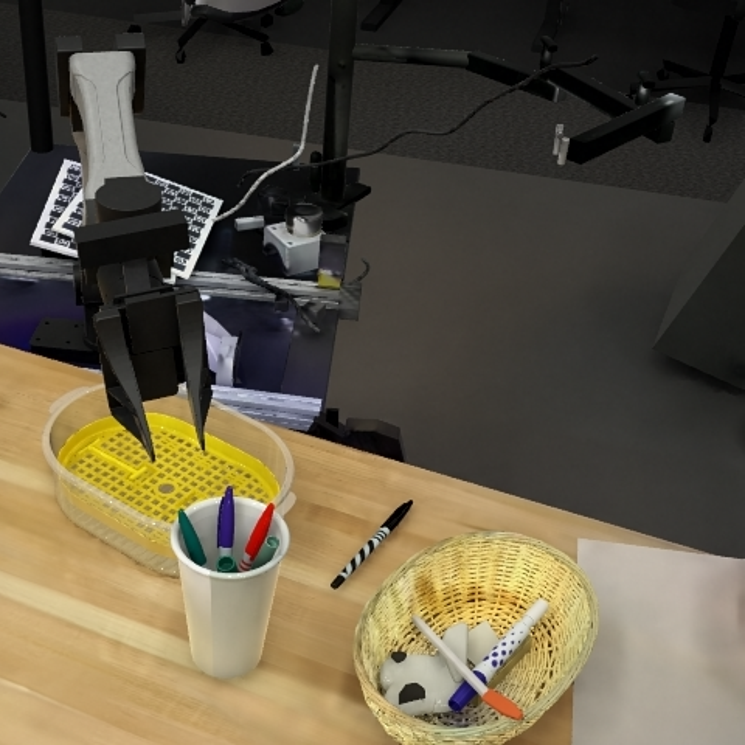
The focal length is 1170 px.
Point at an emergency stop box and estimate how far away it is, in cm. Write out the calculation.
Location: (303, 235)
Edges: (291, 274), (296, 203)
Apparent size = sqrt((296 - 291)^2 + (274 - 203)^2) = 71 px
True size ≈ 10.7 cm
Distance = focal length * true size / apparent size = 1170 * 10.7 / 71 = 176.3 cm
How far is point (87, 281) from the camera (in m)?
1.082
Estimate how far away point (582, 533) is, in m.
1.113
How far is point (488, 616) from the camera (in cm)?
101.2
